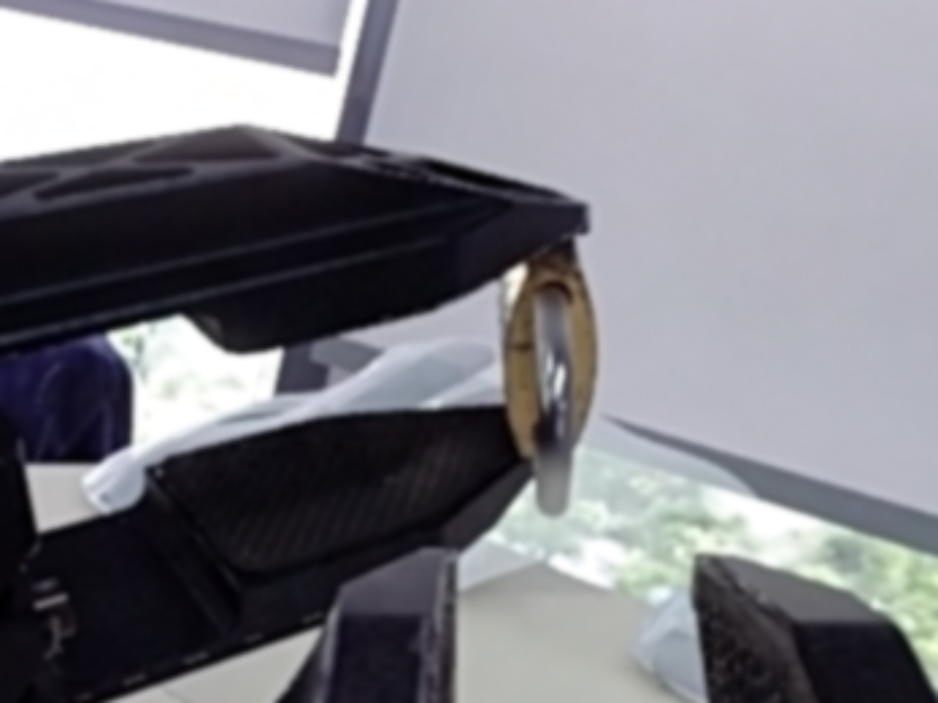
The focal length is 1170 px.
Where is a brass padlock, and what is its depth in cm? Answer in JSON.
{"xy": [533, 369], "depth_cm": 13.7}
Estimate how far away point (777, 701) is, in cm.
7.9
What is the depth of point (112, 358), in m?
1.20
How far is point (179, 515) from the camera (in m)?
0.14
